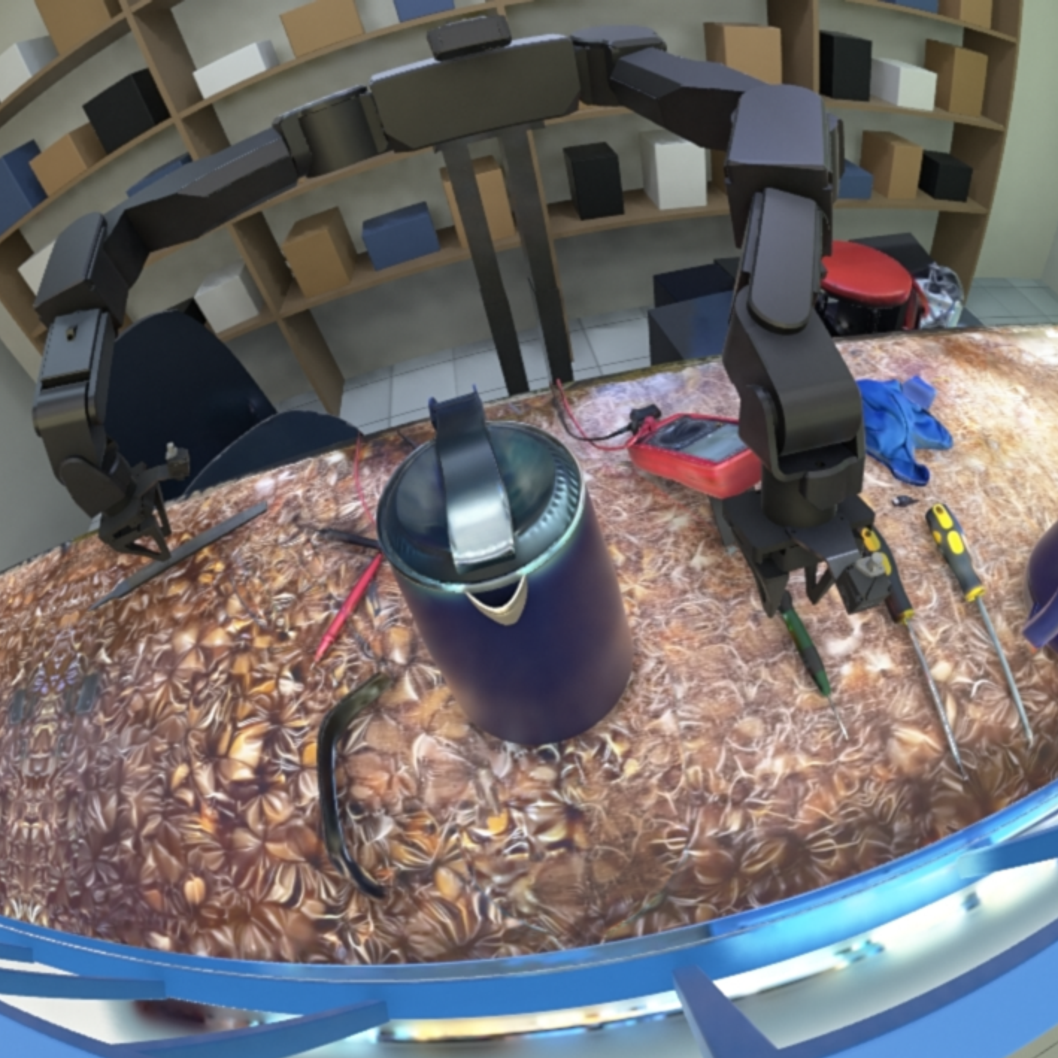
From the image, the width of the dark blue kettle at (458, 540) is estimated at 0.122 meters.
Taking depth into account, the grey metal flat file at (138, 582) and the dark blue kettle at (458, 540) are 0.605 meters apart.
